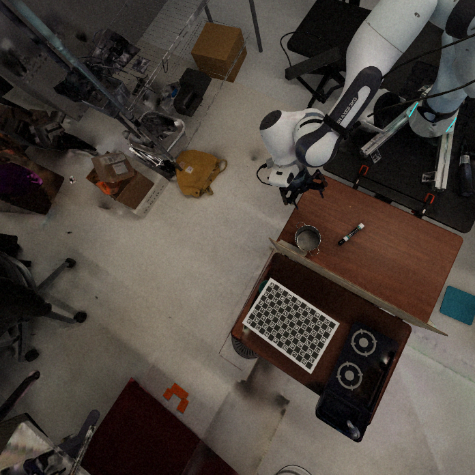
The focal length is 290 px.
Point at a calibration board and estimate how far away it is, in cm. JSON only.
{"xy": [281, 308], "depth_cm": 110.0}
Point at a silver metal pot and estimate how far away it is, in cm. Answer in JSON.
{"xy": [308, 241], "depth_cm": 114.2}
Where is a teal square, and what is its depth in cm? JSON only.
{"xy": [460, 306], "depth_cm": 169.6}
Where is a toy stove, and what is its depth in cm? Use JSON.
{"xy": [360, 383], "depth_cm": 106.1}
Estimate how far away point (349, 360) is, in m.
1.086
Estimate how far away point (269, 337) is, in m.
1.077
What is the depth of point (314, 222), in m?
1.161
